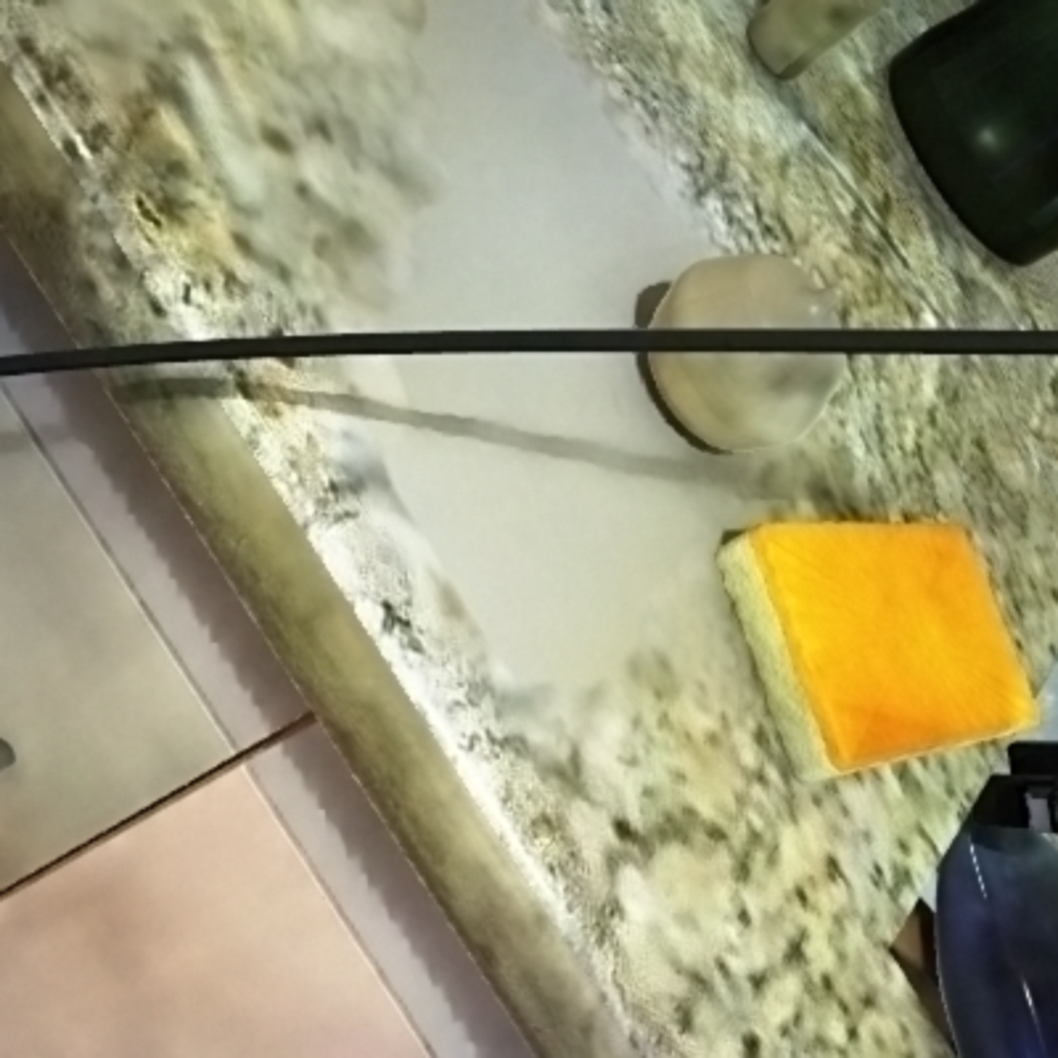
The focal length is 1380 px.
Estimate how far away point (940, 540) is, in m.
0.439
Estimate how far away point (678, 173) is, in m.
0.462
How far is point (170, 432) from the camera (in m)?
0.299
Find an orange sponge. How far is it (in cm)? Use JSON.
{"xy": [876, 638], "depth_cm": 38.9}
